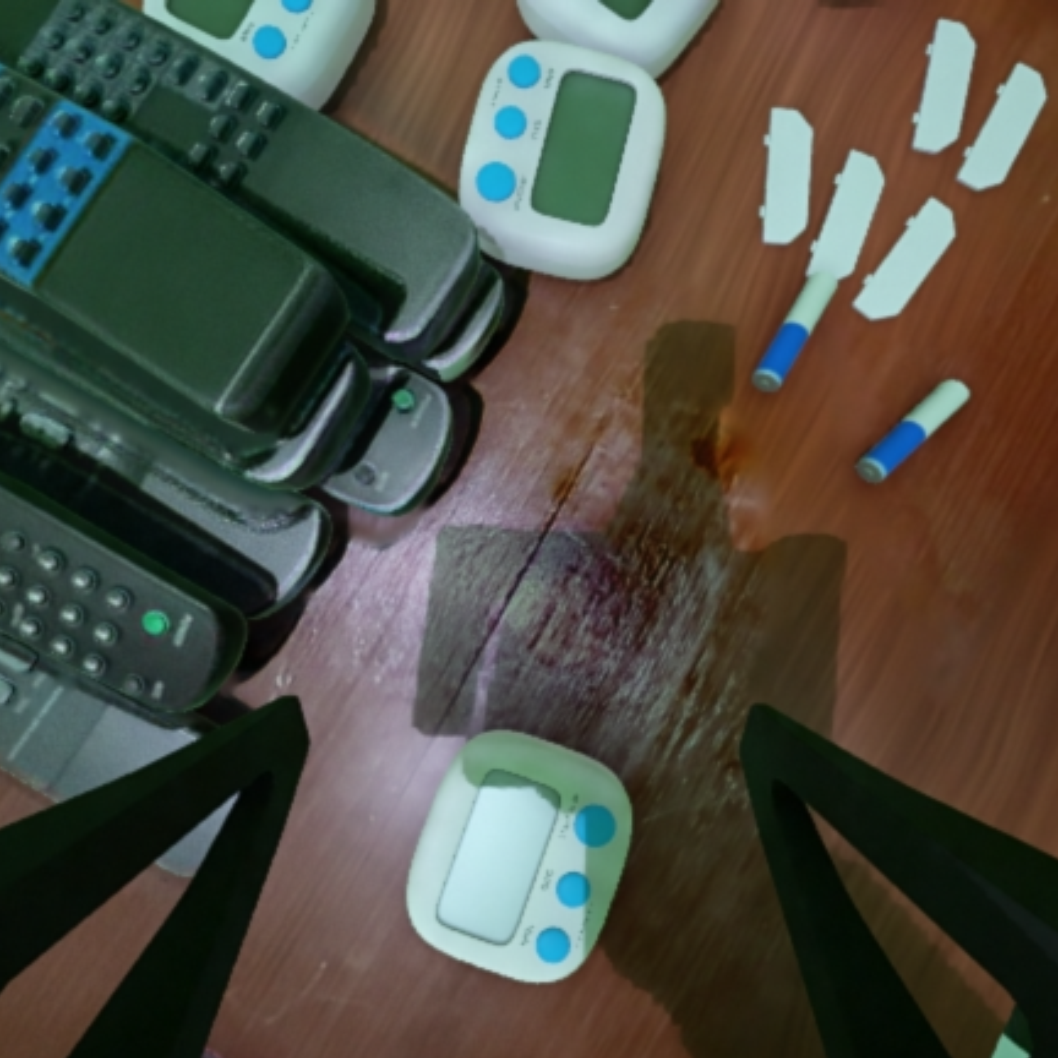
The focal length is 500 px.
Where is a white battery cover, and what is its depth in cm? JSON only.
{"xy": [794, 172], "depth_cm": 19.0}
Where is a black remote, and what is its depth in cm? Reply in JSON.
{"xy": [84, 221], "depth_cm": 12.5}
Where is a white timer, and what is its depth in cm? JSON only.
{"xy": [542, 824], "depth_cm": 16.4}
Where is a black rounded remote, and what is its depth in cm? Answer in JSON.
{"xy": [77, 579], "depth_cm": 14.2}
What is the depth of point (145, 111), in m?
0.151
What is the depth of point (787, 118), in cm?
19.1
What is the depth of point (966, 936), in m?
0.055
